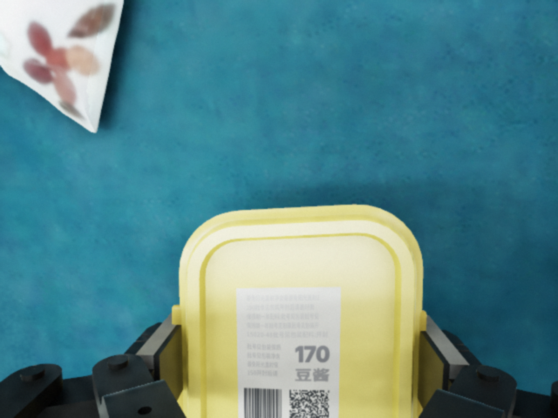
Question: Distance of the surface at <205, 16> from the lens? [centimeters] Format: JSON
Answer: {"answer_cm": 16.8}

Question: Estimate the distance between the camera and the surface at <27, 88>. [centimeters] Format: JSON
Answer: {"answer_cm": 17.6}

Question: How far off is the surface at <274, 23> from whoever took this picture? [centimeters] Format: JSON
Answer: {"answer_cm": 16.7}

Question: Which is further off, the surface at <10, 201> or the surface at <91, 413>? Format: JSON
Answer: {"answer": "surface at <10, 201>"}

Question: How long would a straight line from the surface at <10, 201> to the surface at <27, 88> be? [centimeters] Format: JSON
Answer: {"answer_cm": 5.2}

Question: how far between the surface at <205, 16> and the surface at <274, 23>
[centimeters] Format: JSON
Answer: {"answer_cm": 2.9}

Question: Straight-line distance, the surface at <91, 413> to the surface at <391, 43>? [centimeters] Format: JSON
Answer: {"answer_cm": 16.5}

